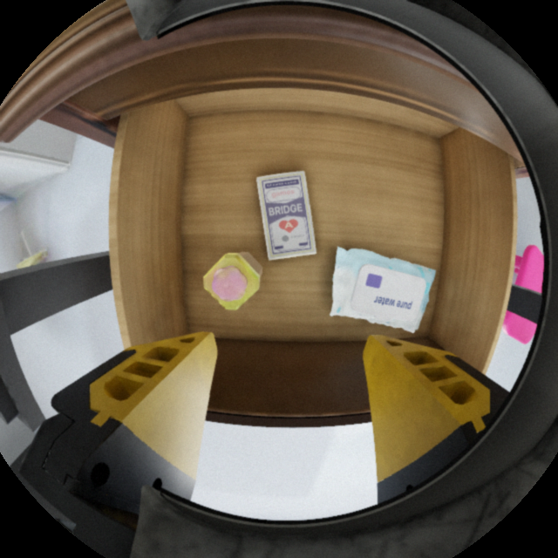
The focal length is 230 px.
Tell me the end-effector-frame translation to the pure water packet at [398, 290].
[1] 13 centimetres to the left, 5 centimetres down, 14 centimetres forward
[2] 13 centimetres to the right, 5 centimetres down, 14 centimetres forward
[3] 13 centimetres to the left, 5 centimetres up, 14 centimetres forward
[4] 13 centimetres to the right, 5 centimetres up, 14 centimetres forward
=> 2
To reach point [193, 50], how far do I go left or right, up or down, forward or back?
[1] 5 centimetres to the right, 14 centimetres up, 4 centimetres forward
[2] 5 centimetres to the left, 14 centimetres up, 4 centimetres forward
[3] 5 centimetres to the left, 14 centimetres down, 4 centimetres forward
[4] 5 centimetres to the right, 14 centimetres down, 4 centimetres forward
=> 2
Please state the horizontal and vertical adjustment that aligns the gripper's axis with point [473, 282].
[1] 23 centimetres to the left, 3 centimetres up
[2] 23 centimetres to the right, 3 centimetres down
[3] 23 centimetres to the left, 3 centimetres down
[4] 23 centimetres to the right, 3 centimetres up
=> 2
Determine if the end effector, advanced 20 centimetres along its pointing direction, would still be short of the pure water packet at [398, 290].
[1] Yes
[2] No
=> 2
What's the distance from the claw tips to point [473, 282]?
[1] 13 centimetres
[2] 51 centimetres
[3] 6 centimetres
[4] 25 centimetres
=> 4
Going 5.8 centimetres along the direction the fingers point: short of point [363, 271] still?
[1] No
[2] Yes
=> 2
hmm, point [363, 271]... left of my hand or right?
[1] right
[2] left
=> 1
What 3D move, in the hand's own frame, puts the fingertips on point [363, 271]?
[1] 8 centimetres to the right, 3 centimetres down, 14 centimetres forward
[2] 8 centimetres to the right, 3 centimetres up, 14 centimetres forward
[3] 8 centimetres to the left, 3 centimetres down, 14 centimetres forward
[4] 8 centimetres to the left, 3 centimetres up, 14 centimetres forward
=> 1
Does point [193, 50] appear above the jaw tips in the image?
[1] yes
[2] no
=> 1
